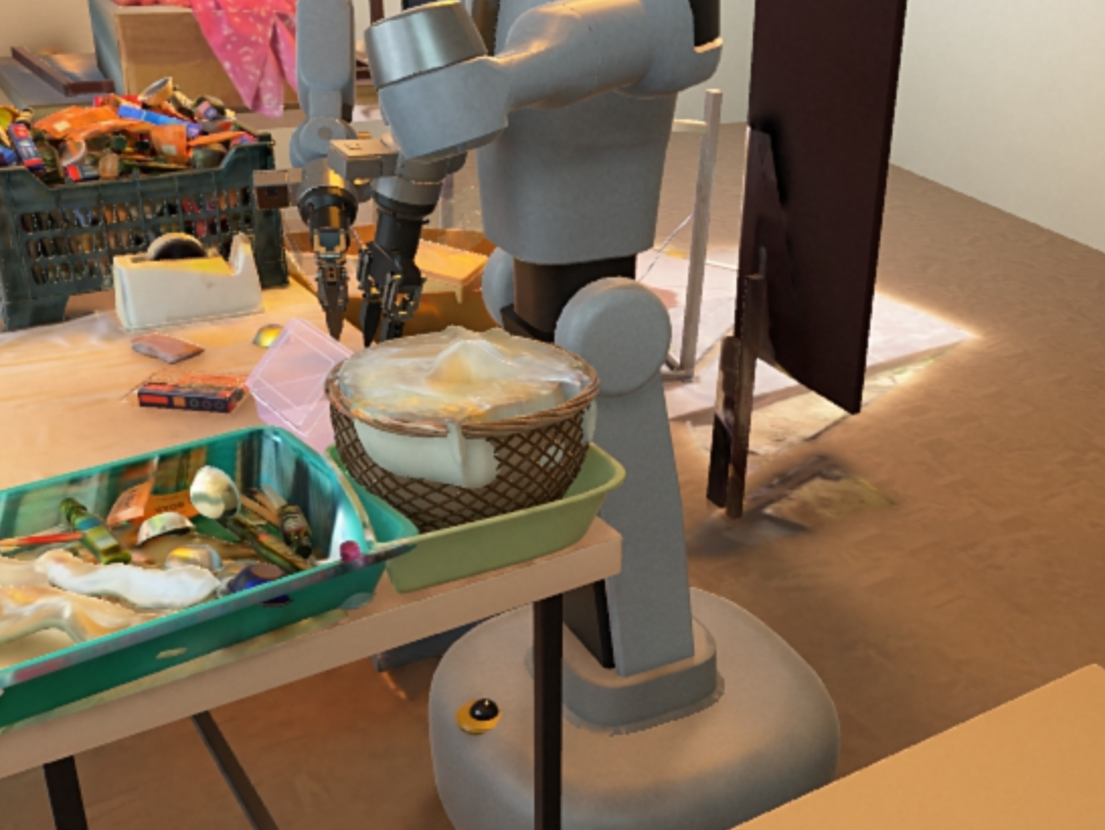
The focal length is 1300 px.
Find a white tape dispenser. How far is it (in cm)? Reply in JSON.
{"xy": [142, 306], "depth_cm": 184.0}
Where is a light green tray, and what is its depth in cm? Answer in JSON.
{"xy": [498, 551], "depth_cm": 127.3}
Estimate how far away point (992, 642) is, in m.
2.481
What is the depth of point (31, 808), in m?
1.948
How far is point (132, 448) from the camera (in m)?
1.510
